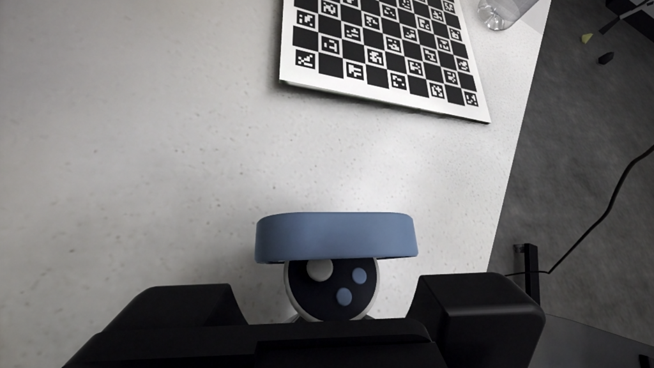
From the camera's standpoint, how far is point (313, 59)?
255 mm

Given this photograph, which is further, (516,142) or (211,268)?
(516,142)

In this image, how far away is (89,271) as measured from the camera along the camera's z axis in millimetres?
171

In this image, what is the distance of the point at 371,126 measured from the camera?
27.5 centimetres

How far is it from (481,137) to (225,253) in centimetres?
35.1

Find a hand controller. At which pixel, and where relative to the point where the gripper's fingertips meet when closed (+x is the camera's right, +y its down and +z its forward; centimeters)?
[313,275], offset (-0.7, -4.0, -3.1)

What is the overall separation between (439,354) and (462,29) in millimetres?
478

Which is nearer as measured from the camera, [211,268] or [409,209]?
[211,268]

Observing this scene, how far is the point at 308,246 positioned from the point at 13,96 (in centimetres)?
29.5

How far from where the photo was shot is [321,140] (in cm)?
25.2

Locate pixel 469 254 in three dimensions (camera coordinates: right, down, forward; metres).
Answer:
(0.162, 0.080, 0.256)

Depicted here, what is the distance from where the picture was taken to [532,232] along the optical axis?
1.414 meters

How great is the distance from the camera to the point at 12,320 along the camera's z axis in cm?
15.4

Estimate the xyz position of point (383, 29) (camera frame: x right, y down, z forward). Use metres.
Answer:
(0.077, -0.210, 0.307)

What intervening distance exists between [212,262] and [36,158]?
6.46 inches

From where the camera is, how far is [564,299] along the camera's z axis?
132.5 cm

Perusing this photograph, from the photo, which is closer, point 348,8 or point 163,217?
point 163,217

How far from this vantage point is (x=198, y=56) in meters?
0.246
